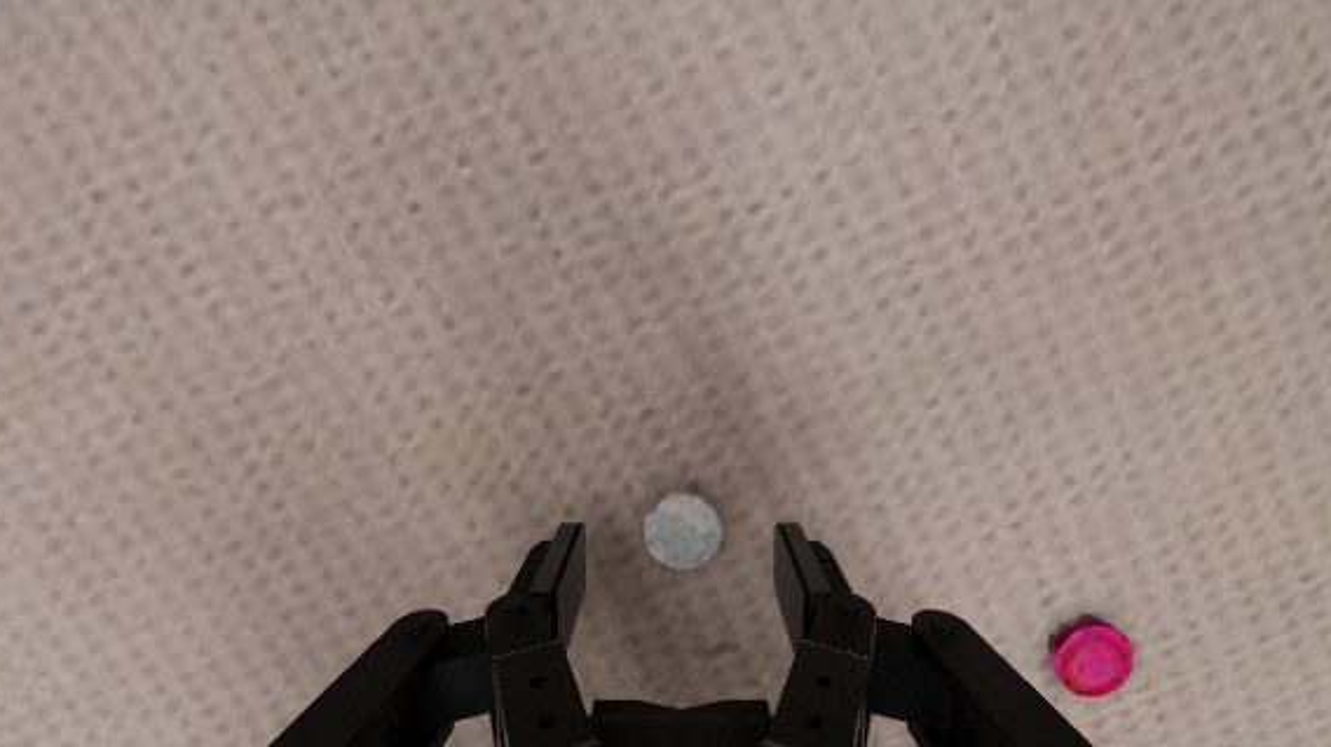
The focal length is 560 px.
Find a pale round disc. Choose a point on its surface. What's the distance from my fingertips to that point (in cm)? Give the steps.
Where the fingertips would meet: pixel (680, 557), depth ≈ 16.5 cm
Pale round disc: pixel (694, 535), depth ≈ 19.8 cm
Forward = object depth - fingertip depth = 19.8 - 16.5 = 3.3 cm
Right of the fingertips ≈ 0.5 cm
Down from the fingertips ≈ 0.6 cm
Distance = √(forward² + right² + down²) = √(3.3² + 0.5² + 0.6²) = 3.4 cm
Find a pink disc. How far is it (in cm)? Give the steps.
Location: (1095, 663)
Edge pixels: (1064, 631), (1119, 687)
Size in pixels = √((1119 - 1064)² + (687 - 631)²) = 78 px
True size ≈ 3.0 cm
Distance = focal length · true size / size in pixels = 560 · 3.0 / 78 = 21.5 cm
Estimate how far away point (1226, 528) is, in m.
0.206
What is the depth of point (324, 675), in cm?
21.1
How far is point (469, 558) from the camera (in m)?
0.206
